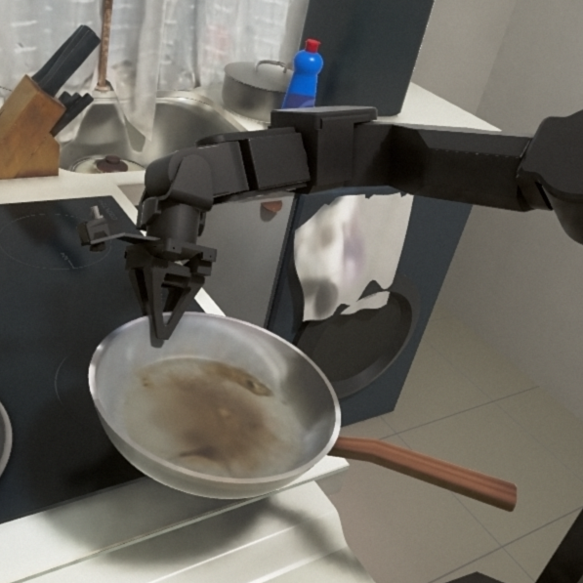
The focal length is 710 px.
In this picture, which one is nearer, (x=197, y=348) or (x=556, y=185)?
(x=556, y=185)

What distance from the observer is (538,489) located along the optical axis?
2.161 m

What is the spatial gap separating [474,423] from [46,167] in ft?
5.465

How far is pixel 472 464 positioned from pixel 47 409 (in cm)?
169.4

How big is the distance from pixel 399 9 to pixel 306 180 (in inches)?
40.21

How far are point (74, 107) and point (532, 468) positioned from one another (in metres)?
1.753

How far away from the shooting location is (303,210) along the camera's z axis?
158.4 cm

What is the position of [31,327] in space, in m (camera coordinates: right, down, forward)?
(-0.323, 0.045, 0.871)

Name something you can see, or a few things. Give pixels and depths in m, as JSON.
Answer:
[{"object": "black knives", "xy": [72, 65], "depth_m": 1.169}, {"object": "grey frying pan", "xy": [197, 385], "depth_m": 0.758}, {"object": "wooden knife block", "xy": [28, 147], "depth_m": 1.182}, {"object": "blue bottle", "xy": [303, 70], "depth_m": 1.530}, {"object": "steel pot", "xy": [238, 95], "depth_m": 1.668}]

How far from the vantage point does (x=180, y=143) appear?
1.838m

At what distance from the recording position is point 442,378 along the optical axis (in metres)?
2.533

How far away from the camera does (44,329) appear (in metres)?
0.873

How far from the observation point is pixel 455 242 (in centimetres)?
197.3

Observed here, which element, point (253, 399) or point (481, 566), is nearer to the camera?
point (253, 399)

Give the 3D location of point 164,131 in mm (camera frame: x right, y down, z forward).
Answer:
(-324, -409, 1801)

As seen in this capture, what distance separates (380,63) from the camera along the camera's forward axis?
1.795 m

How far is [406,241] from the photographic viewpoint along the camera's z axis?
185.1 centimetres
